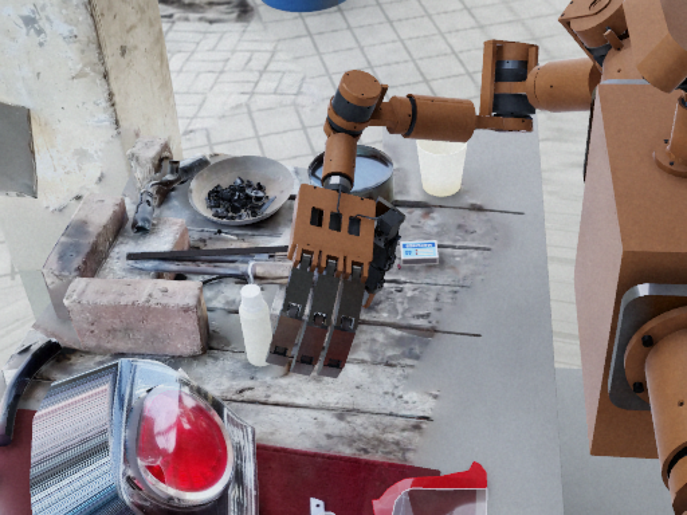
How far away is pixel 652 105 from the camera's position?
1089mm

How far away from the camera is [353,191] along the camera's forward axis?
1888mm

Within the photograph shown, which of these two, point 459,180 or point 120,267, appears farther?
point 459,180

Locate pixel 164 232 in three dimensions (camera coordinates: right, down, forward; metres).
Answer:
(-0.322, -0.045, 1.798)

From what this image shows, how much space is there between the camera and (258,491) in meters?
1.40

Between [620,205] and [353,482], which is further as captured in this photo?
[353,482]

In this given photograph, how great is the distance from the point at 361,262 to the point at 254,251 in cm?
33.2

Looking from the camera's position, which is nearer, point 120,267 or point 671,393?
point 671,393

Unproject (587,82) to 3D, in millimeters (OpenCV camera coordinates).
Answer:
(357, -256, 1463)

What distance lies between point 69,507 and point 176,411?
0.607ft

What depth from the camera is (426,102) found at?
159.3cm

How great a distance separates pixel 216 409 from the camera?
1.43 metres

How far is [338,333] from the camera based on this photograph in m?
1.39

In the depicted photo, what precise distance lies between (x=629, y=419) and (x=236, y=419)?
0.62 metres

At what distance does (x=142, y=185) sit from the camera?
1898 mm

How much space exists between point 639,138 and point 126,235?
103.6 centimetres

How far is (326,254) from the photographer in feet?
4.57
